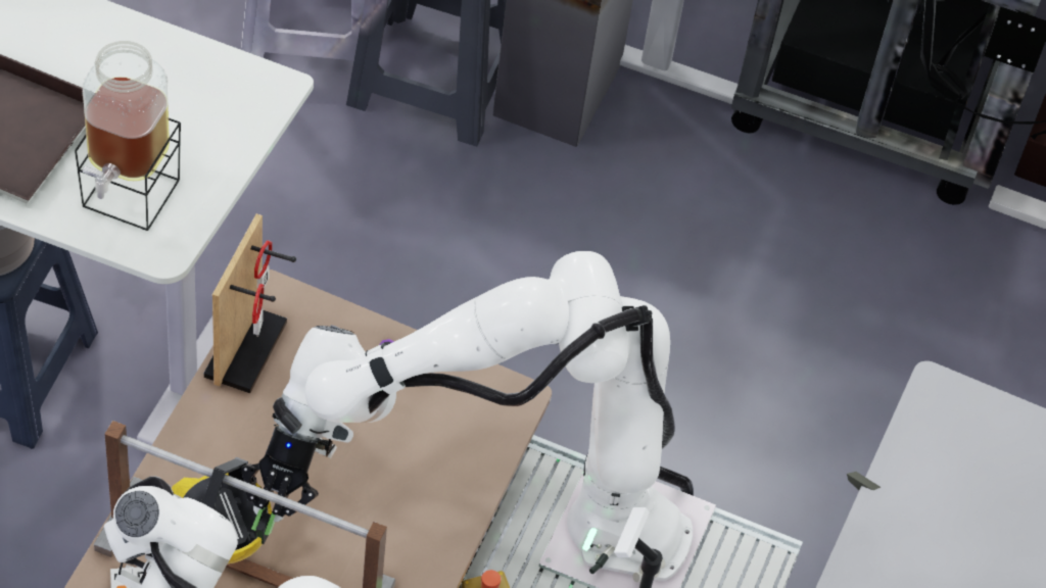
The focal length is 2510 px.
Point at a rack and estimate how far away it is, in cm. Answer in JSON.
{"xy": [378, 552], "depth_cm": 400.9}
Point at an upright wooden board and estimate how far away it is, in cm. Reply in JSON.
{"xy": [235, 285], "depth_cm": 432.7}
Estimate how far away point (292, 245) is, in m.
5.77
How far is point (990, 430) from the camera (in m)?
4.71
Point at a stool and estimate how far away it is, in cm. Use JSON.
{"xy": [22, 403], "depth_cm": 527.9}
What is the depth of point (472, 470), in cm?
440.8
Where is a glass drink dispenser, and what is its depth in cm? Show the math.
Position in the image: (122, 89)
Edges: (85, 119), (168, 119)
Apparent size = 168 − 85 = 83 px
True size ≈ 15.1 cm
Depth = focal length × true size / apparent size = 2510 × 15.1 / 83 = 456.6 cm
